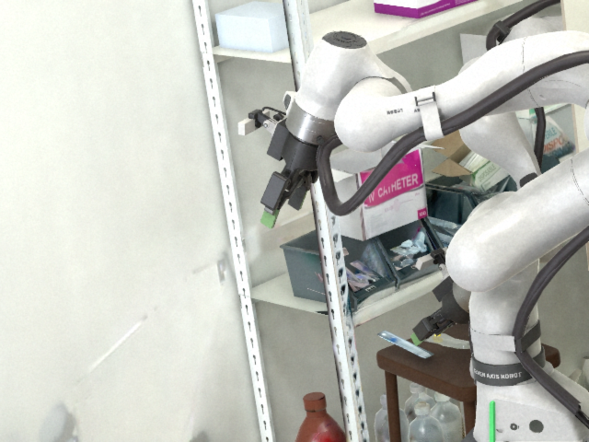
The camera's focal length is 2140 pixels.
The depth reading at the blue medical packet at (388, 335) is 4.14 m.
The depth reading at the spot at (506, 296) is 3.44 m.
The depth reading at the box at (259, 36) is 4.27 m.
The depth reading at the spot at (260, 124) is 3.51 m.
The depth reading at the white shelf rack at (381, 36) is 4.27 m.
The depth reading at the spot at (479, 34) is 4.83 m.
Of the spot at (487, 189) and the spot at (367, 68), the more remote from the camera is the spot at (487, 189).
